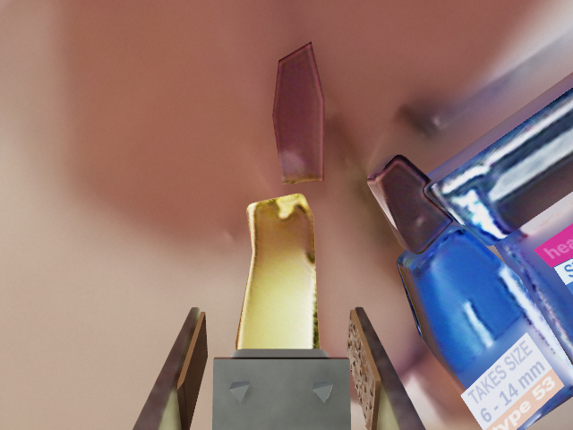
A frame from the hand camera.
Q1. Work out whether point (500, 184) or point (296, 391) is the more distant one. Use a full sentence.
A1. As for point (500, 184) and point (296, 391), the farther away is point (500, 184).

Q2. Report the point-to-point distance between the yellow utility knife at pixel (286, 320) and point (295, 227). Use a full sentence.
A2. As the crow flies, the yellow utility knife at pixel (286, 320) to point (295, 227) is 45 mm.

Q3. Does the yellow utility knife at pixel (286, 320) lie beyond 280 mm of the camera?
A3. No

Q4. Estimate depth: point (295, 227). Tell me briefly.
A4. The image puts point (295, 227) at a depth of 189 mm.

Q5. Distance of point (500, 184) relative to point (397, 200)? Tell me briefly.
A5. The distance of point (397, 200) from point (500, 184) is about 43 mm.

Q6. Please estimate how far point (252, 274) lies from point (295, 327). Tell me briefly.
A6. Point (252, 274) and point (295, 327) are 33 mm apart.

